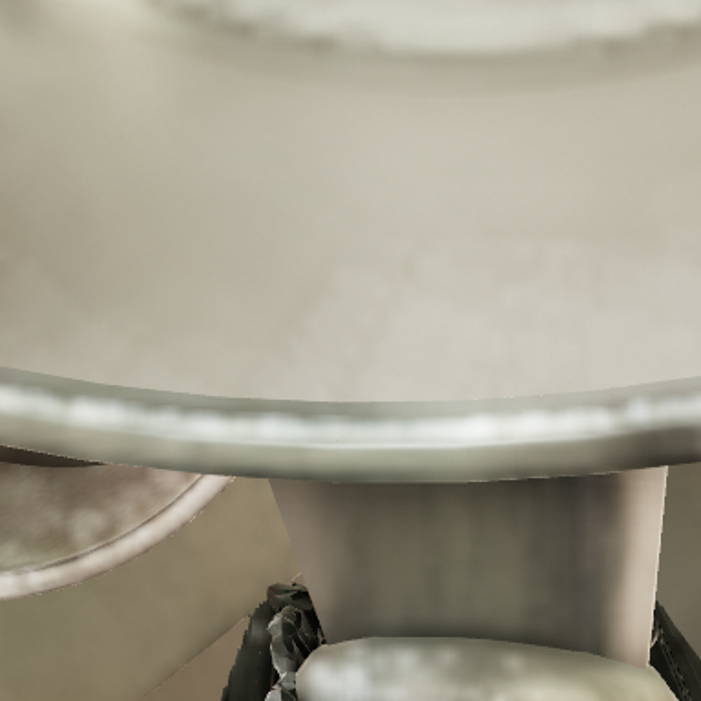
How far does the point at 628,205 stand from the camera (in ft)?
0.291

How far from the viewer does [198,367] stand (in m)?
0.070

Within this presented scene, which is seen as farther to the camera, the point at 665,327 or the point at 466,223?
the point at 466,223

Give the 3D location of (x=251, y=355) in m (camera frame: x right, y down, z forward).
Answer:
(-0.005, 0.000, 0.071)

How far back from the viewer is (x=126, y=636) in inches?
15.12

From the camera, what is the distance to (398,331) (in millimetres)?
73

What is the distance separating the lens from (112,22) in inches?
5.28

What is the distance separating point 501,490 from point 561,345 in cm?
2.2

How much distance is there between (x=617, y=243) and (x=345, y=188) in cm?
2.5

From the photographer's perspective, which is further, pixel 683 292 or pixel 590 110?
pixel 590 110

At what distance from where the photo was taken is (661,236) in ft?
0.266

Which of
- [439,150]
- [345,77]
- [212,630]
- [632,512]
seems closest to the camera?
[632,512]

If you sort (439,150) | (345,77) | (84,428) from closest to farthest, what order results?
1. (84,428)
2. (439,150)
3. (345,77)

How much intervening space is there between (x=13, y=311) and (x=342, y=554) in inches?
1.15

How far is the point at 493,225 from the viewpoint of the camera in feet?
0.294

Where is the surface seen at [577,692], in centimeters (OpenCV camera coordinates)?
(1.4, 2.1, 8.5)

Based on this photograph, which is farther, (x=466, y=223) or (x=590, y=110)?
(x=590, y=110)

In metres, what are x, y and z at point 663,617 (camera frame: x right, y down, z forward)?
(0.023, 0.020, 0.104)

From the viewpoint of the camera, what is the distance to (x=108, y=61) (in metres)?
0.124

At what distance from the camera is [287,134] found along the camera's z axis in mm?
114

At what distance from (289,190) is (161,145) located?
1.3 cm
